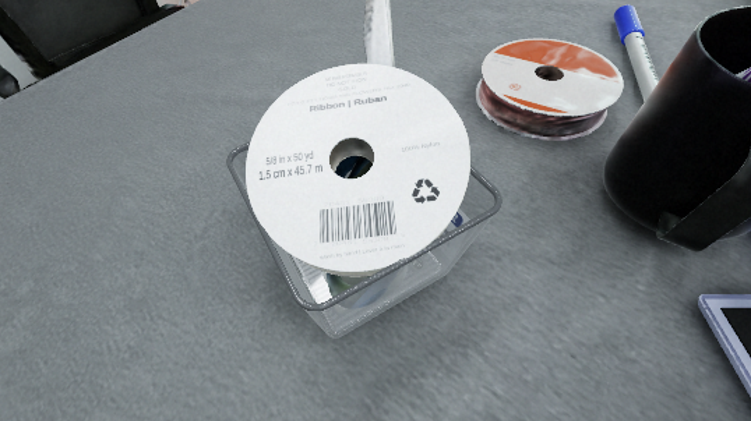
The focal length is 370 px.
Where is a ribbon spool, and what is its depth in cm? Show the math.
Position in the image: (390, 116)
Opposite edges: (256, 217), (459, 116)
Span in pixels = √((459 − 256)² + (217 − 116)²) = 227 px
True span ≈ 9.8 cm
Depth = focal length × true span / span in pixels = 370 × 9.8 / 227 = 16.0 cm
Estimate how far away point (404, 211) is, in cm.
15.3
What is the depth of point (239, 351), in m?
0.205
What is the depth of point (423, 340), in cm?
20.1
